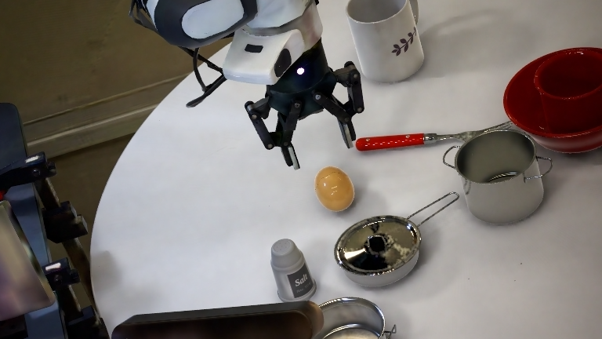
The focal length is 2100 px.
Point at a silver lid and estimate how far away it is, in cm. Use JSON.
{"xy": [382, 247], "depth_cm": 238.4}
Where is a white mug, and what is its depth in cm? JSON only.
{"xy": [390, 53], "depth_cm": 262.9}
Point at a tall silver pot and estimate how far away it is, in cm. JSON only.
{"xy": [504, 154], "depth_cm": 245.2}
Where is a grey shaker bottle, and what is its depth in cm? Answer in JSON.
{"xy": [294, 264], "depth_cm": 236.1}
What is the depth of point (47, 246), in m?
2.412
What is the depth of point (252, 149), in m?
2.626
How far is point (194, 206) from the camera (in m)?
2.569
